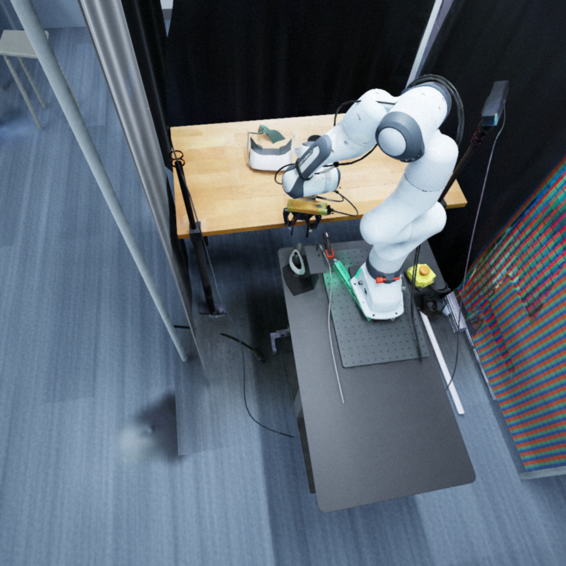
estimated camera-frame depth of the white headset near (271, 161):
174 cm
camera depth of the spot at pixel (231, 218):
166 cm
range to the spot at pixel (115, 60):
107 cm
